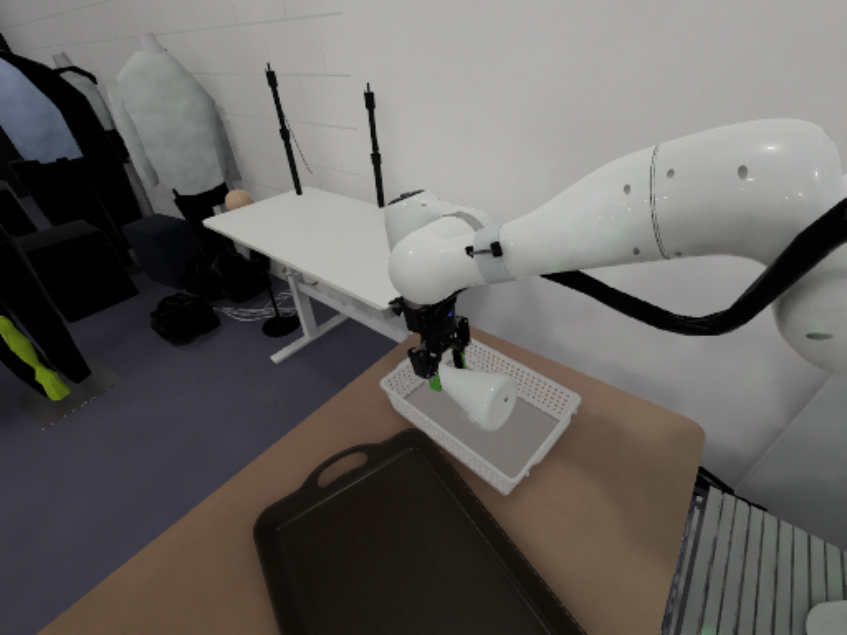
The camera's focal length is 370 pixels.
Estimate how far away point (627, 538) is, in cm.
52.0
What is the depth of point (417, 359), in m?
0.639
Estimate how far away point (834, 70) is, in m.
0.766
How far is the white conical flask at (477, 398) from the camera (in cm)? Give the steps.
Actual size ≈ 12.0 cm
Opposite edges: (448, 393), (514, 406)
Apparent size = √((514 - 448)² + (406 - 393)²) = 67 px
Depth = focal length × actual size / apparent size = 370 × 12.0 / 67 = 66.3 cm
